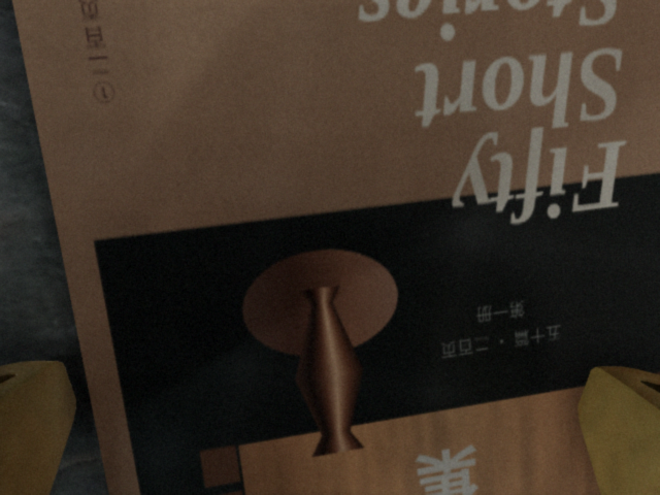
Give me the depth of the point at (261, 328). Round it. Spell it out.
Ten centimetres
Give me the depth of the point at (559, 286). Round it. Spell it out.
Eleven centimetres
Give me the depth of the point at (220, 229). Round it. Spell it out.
Ten centimetres
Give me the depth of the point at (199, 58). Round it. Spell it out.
Nine centimetres
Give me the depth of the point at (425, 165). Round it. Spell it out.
Ten centimetres
